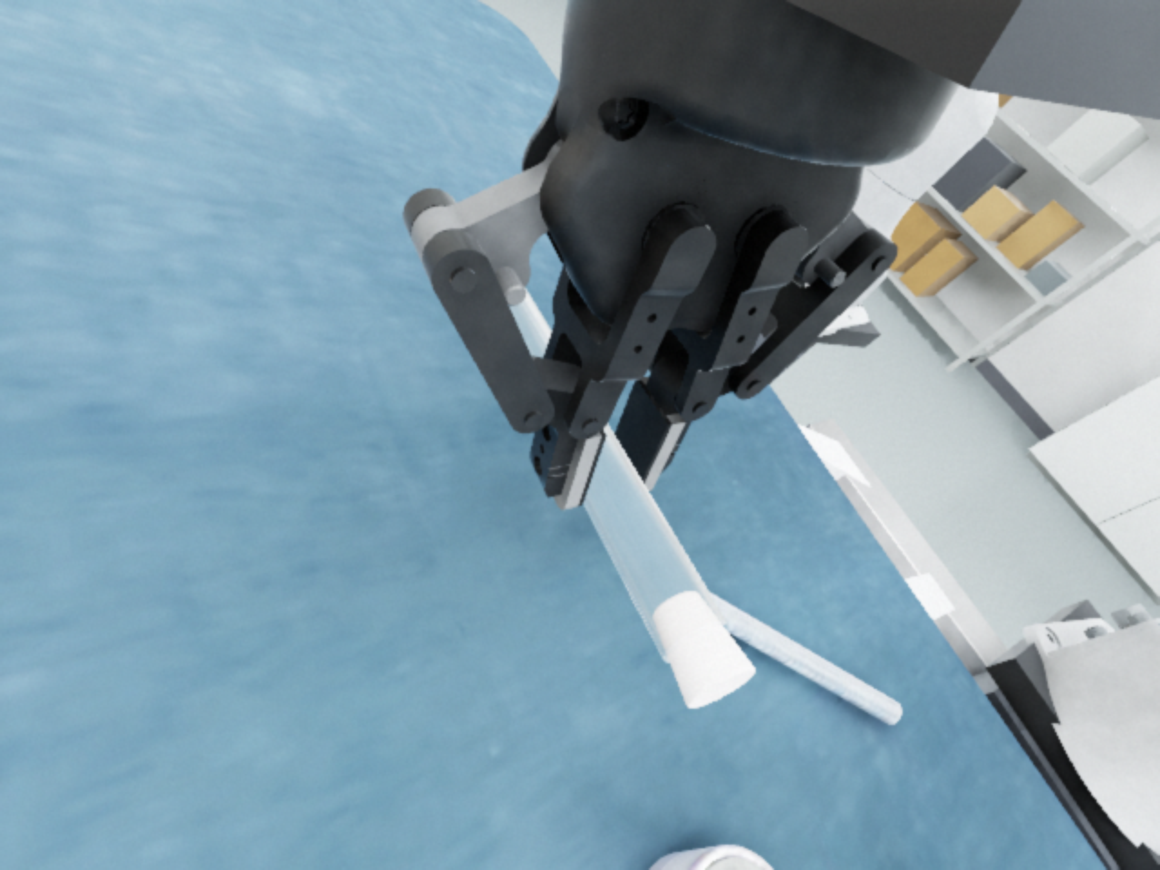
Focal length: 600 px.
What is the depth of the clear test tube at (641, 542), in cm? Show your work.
Actual span ≈ 2.0 cm
Edges: (612, 560), (670, 525)
Span in the image = √((670 − 612)² + (560 − 525)²) = 68 px
Depth = focal length × actual span / span in the image = 600 × 2.0 / 68 = 17.6 cm
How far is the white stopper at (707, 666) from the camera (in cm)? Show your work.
Actual span ≈ 1.9 cm
Edges: (678, 681), (740, 649)
Span in the image = √((740 − 678)² + (681 − 649)²) = 70 px
Depth = focal length × actual span / span in the image = 600 × 1.9 / 70 = 16.3 cm
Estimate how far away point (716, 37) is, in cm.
8.8
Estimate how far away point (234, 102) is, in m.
0.391
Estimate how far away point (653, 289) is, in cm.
12.8
